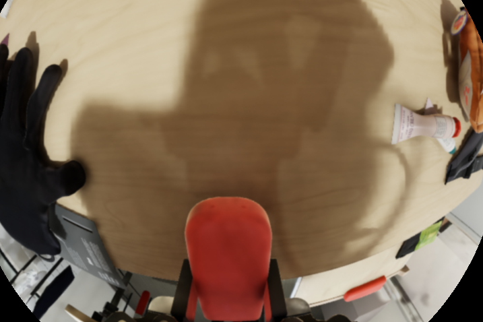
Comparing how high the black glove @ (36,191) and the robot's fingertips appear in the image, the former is higher.
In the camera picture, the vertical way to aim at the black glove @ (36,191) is up.
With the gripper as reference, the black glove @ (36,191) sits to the left.
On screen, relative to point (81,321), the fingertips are higher.
